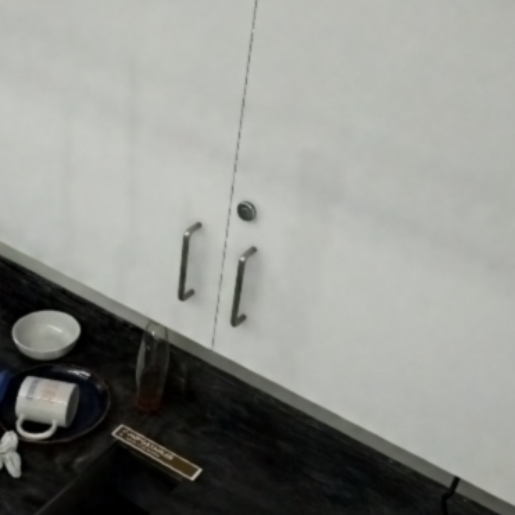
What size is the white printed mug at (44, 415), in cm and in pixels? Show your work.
Real size ≈ 10.9 cm
Edge pixels: (40, 439), (51, 380)
Size in the image = √((51 − 40)² + (439 − 380)²) = 60 px
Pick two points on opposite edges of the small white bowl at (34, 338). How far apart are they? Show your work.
Real size ≈ 13.5 cm
Edge pixels: (12, 335), (79, 335)
Size in the image = 79 − 12 = 67 px
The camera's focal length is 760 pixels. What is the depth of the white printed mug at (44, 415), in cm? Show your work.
Distance = focal length × real size ÷ size in the image = 760 × 10.9 ÷ 60 = 138.1 cm
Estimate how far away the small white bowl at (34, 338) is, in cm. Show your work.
Distance = focal length × real size ÷ size in the image = 760 × 13.5 ÷ 67 = 153.1 cm
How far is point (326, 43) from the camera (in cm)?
74.8
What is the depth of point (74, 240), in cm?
106.0
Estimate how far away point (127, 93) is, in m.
0.905
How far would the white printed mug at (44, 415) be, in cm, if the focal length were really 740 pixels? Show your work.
Distance = focal length × real size ÷ size in the image = 740 × 10.9 ÷ 60 = 134.4 cm
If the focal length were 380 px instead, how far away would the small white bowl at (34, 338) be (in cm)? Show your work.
Distance = focal length × real size ÷ size in the image = 380 × 13.5 ÷ 67 = 76.6 cm
